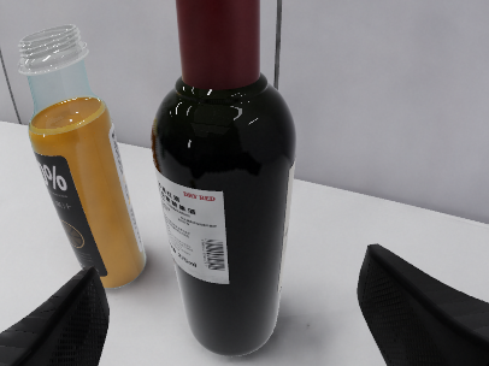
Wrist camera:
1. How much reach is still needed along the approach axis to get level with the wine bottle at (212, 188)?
1 inch
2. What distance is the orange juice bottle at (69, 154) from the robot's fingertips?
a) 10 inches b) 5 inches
b)
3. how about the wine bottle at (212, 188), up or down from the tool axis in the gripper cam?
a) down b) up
b)
